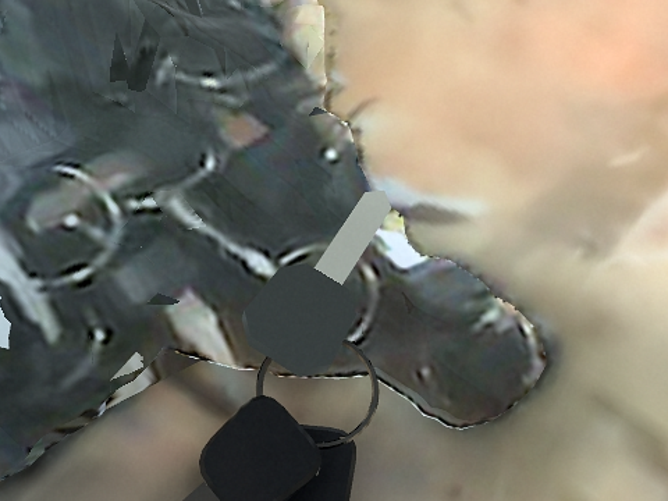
So how far away from us is the single key at (316, 297) in this picture in centimeters?
18.0
How far is it from pixel (67, 17) over to the single key at (316, 297) in centimeters?
7.2
is the black keys at (284, 451) further away than 8 cm from cam
True or false?
True
Could you check if pixel (53, 312) is closer to the camera than 10 cm? True or false?
False
Camera-to-pixel (177, 187) range in centimeters?
17.9
